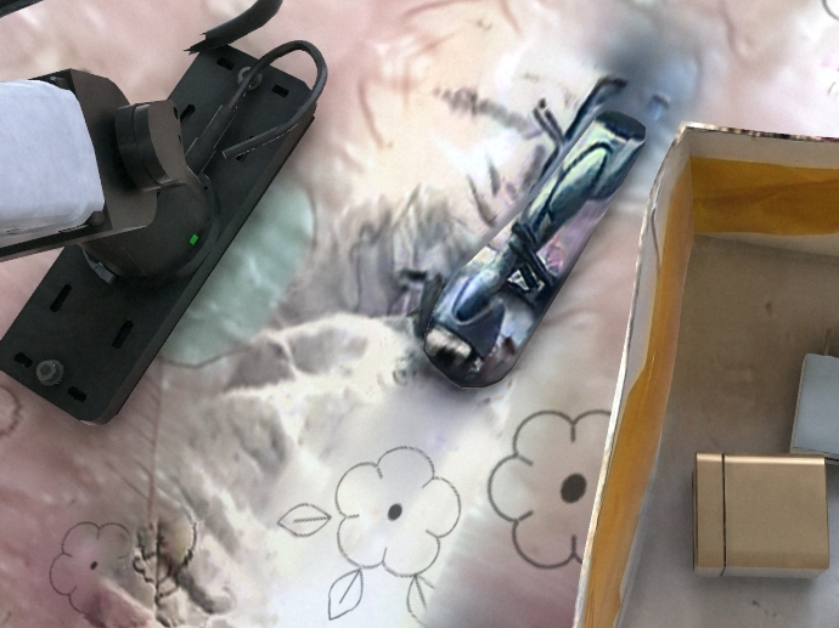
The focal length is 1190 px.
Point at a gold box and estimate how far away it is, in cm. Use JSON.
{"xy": [782, 522], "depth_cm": 46.6}
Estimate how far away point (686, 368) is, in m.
0.539
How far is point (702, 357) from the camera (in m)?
0.539
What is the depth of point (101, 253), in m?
0.544
